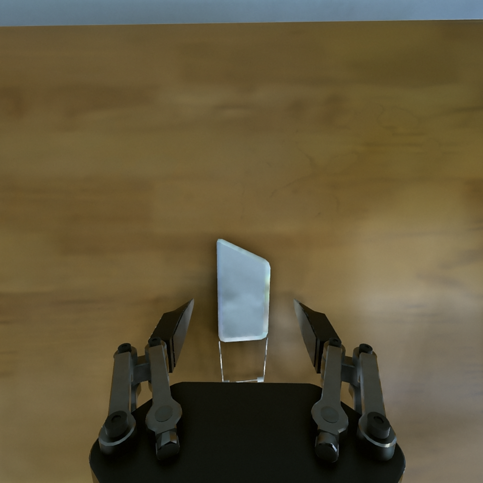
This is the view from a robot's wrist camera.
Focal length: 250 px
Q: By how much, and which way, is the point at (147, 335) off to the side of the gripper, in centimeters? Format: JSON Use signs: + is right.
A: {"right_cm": -7.9}
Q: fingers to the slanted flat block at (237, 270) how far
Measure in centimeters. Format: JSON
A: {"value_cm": 2.3}
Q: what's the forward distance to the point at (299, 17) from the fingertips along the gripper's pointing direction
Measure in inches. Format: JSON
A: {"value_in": 9.2}
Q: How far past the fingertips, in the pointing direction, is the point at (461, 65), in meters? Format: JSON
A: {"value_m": 0.110}
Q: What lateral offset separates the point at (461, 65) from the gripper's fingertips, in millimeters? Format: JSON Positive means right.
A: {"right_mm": 214}
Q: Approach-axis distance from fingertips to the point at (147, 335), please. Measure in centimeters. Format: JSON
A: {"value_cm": 0.8}
